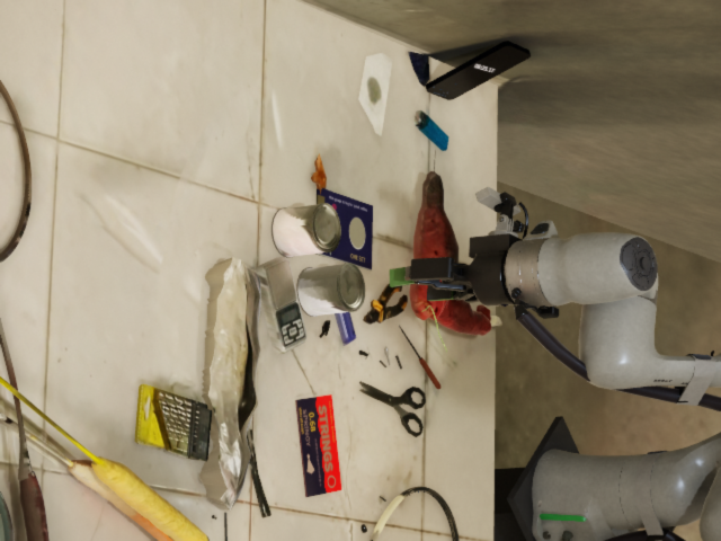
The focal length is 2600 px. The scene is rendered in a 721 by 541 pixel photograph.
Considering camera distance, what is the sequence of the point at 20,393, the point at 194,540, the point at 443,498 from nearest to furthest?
the point at 20,393
the point at 194,540
the point at 443,498

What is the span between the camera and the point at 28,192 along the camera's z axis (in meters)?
3.042

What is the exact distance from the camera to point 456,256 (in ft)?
12.137

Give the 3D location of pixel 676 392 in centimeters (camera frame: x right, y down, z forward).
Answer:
(40.9, 15.8, 336.4)

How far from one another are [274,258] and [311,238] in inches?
2.52

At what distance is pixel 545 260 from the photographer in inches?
129.21

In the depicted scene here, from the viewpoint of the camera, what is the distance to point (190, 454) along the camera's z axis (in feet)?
10.620

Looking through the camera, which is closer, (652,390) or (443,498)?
(652,390)

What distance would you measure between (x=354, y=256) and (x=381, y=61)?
299mm

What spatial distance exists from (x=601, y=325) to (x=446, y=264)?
0.212 m

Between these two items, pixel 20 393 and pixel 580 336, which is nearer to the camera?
pixel 20 393

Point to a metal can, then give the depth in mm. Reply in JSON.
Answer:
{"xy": [320, 295], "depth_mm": 3455}

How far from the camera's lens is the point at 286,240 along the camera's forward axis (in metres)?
3.431

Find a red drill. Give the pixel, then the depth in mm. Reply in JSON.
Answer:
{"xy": [433, 216], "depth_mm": 3687}

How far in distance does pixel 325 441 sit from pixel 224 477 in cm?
27.7

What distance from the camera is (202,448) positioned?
3.257 meters

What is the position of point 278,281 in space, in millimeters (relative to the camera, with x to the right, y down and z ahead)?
(-107, 14, 3414)

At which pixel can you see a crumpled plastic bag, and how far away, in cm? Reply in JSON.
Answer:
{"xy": [228, 306], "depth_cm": 330.7}

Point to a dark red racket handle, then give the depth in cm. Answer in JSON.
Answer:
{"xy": [38, 533], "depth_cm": 296.3}

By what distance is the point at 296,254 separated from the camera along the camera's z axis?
3447 mm

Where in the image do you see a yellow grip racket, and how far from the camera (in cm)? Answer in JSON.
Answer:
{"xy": [131, 488], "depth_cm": 308.0}

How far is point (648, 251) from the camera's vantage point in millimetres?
3262
